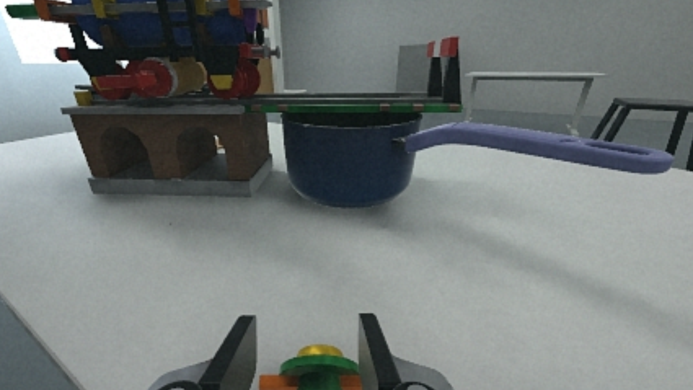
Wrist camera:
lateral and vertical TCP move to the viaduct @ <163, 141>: left: 0.181 meters and up: 0.107 meters
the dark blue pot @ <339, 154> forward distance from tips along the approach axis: 0.175 meters
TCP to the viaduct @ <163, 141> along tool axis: 0.225 meters
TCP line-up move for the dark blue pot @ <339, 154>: right: 0.023 meters and up: 0.087 meters
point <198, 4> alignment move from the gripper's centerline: left: 0.113 meters and up: 0.229 meters
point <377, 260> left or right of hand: right
